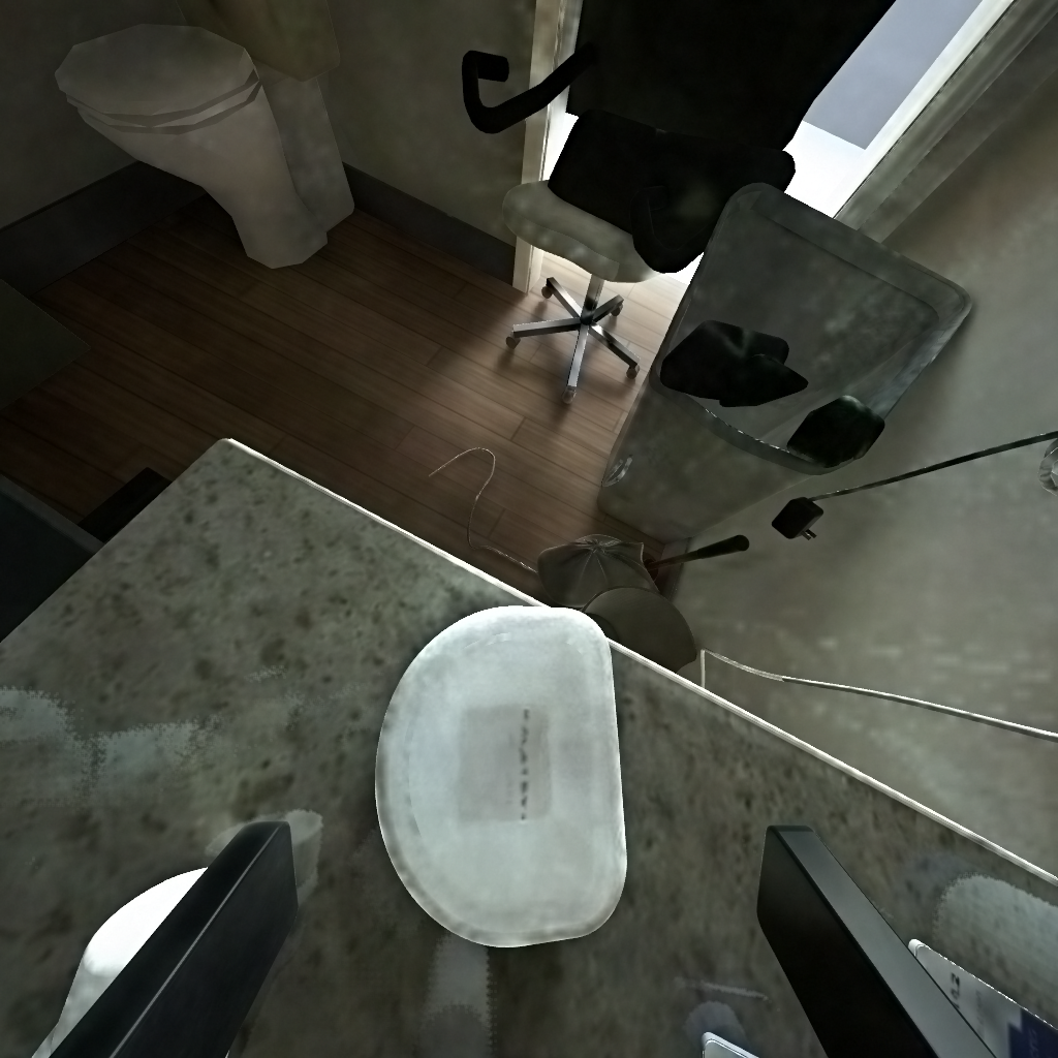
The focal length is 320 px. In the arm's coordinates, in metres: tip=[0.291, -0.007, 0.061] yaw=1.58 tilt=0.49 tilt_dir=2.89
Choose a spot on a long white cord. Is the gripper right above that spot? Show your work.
Long white cord: pixel (999, 724)
Going straight down, the gripper lands at: (519, 774)
Offset right in the picture ≈ 0.368 m
Offset up in the picture ≈ -0.028 m (as if seen from straight overhead; perspective puts the point's pixel above the landing spot)
Picture right, in the arm's axes = (cos(yaw), sin(yaw)) = (cos(1.58), sin(1.58)) = (-0.009, 1.000)
Picture up, in the arm's axes = (-sin(yaw), cos(yaw)) = (-1.000, -0.009)
Move = offset right × picture right + offset up × picture up = 0.368 × (-0.009, 1.000) + (-0.028) × (-1.000, -0.009) = (0.025, 0.368) m
New position = tip + move = (0.291, -0.007) + (0.025, 0.368) = (0.316, 0.361) m
Distance to move = √(0.025² + 0.368²) = 0.369 m
Lined up (within 0.02 m)? 0.369 ≥ 0.02, so no
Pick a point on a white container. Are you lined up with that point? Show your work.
White container: pixel (510, 682)
Going straight down, the gripper lands at: (519, 774)
Offset right in the picture ≈ -0.003 m
Offset up in the picture ≈ 0.022 m
Picture right, in the arm's axes = (cos(yaw), sin(yaw)) = (cos(1.58), sin(1.58)) = (-0.009, 1.000)
Picture up, in the arm's axes = (-sin(yaw), cos(yaw)) = (-1.000, -0.009)
Move = offset right × picture right + offset up × picture up = -0.003 × (-0.009, 1.000) + 0.022 × (-1.000, -0.009) = (-0.022, -0.003) m
New position = tip + move = (0.291, -0.007) + (-0.022, -0.003) = (0.269, -0.010) m
Distance to move = √((-0.022)² + (-0.003)²) = 0.022 m
Lined up (within 0.02 m)? 0.022 ≥ 0.02, so no
